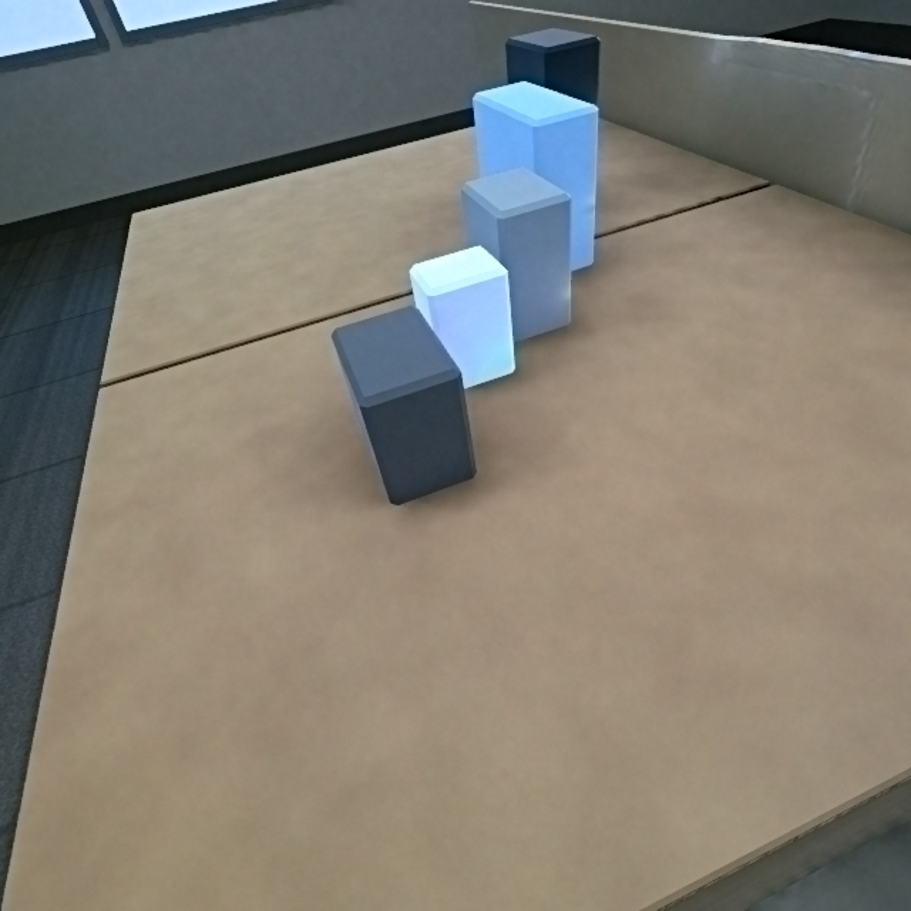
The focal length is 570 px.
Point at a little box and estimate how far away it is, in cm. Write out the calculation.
Location: (434, 443)
Edges: (382, 314), (440, 489)
Size in pixels = sqrt((440 - 382)^2 + (489 - 314)^2) = 184 px
Physical size ≈ 5.9 cm
Depth = focal length * physical size / size in pixels = 570 * 5.9 / 184 = 18.3 cm
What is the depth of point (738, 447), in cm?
18.0
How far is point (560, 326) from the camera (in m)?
0.242
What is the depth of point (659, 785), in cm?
11.6
